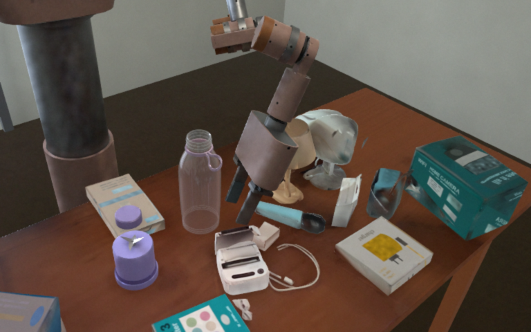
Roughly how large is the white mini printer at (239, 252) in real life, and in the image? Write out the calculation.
Physical size ≈ 11.7 cm
Endpoints: (234, 228), (247, 292)
Size in the image = √((247 - 234)² + (292 - 228)²) = 65 px
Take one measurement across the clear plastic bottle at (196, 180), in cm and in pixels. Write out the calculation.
Physical size ≈ 7.9 cm
Endpoints: (178, 180), (221, 182)
Size in the image = √((221 - 178)² + (182 - 180)²) = 43 px
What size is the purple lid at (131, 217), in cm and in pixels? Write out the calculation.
Physical size ≈ 5.1 cm
Endpoints: (114, 217), (142, 217)
Size in the image = 142 - 114 = 28 px
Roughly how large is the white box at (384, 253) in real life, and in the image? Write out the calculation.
Physical size ≈ 13.3 cm
Endpoints: (356, 231), (412, 275)
Size in the image = √((412 - 356)² + (275 - 231)²) = 71 px
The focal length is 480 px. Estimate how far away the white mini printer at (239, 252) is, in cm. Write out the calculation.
Distance from the camera = focal length · physical size / size in the image = 480 · 11.7 / 65 = 86.4 cm
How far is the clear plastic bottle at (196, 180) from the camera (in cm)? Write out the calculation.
Distance from the camera = focal length · physical size / size in the image = 480 · 7.9 / 43 = 88.2 cm
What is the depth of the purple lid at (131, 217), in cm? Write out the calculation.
Distance from the camera = focal length · physical size / size in the image = 480 · 5.1 / 28 = 87.4 cm
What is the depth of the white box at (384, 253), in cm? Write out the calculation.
Distance from the camera = focal length · physical size / size in the image = 480 · 13.3 / 71 = 89.9 cm
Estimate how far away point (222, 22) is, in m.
1.054
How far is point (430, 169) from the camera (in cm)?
102.3
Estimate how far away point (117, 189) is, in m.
1.015
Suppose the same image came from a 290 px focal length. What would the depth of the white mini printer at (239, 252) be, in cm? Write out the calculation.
Distance from the camera = focal length · physical size / size in the image = 290 · 11.7 / 65 = 52.2 cm
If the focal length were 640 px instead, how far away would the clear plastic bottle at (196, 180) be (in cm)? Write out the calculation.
Distance from the camera = focal length · physical size / size in the image = 640 · 7.9 / 43 = 117.6 cm
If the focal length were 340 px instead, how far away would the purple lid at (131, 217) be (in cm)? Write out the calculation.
Distance from the camera = focal length · physical size / size in the image = 340 · 5.1 / 28 = 61.9 cm
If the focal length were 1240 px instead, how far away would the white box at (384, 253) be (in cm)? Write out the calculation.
Distance from the camera = focal length · physical size / size in the image = 1240 · 13.3 / 71 = 232.3 cm
